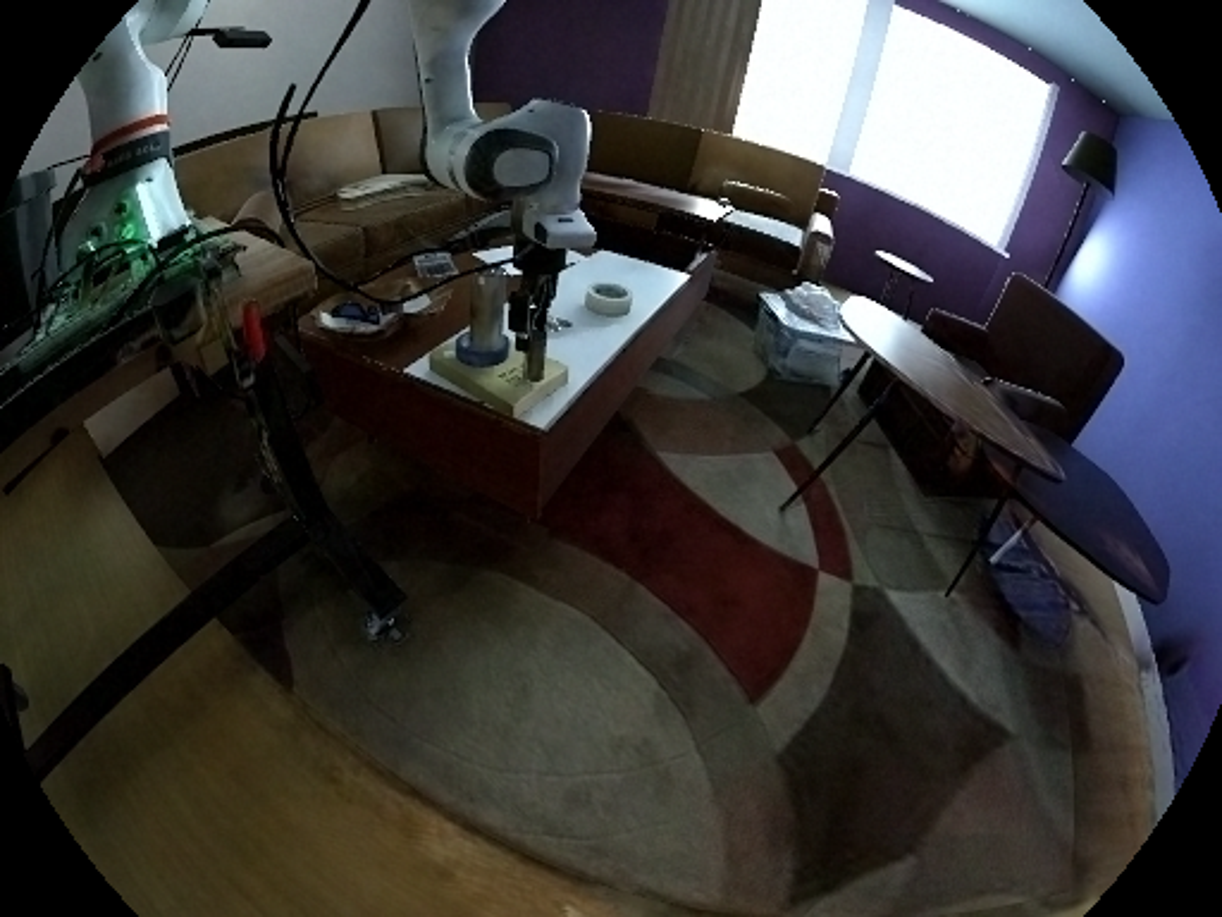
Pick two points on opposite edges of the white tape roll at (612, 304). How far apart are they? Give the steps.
Actual size ~ 10.5 cm
Opposite edges: (585, 299), (632, 299)
Size in the image = 632 - 585 = 47 px
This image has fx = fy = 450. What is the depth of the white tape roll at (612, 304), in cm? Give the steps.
Distance = focal length * actual size / size in the image = 450 * 10.5 / 47 = 100.5 cm
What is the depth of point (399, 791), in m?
0.58
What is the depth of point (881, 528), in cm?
118.6
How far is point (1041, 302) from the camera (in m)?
1.16
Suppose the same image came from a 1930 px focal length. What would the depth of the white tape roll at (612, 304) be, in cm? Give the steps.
Distance = focal length * actual size / size in the image = 1930 * 10.5 / 47 = 431.2 cm
